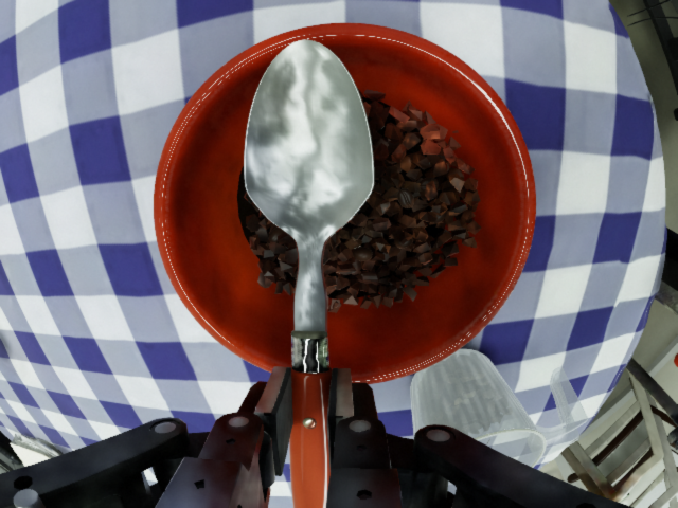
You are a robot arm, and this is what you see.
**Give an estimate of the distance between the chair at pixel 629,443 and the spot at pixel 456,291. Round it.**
approx 177 centimetres

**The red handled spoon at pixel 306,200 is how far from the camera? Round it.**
Maybe 12 centimetres.

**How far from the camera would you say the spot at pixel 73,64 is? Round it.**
Close to 15 centimetres.

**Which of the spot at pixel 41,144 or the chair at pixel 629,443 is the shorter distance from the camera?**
The spot at pixel 41,144 is closest.

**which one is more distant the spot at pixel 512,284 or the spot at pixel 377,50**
The more distant is the spot at pixel 512,284.

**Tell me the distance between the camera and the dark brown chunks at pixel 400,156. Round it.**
I'd estimate 15 centimetres.

